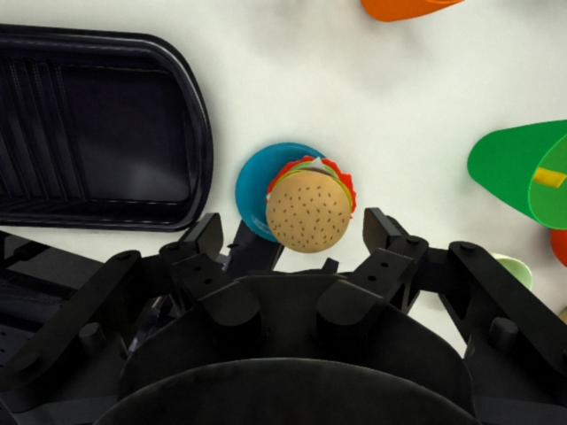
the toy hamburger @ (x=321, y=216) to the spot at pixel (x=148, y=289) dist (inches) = 4.6
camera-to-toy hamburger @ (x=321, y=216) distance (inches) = 7.2
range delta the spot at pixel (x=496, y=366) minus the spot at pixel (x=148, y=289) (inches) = -1.7
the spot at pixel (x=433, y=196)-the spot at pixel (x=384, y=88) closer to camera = spot at pixel (x=384, y=88)
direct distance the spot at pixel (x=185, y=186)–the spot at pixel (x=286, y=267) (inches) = 5.4
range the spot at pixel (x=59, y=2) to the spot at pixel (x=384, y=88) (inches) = 10.3
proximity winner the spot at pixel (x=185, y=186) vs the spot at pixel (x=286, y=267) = spot at pixel (x=185, y=186)
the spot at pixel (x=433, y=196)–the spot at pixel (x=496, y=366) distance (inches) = 8.9
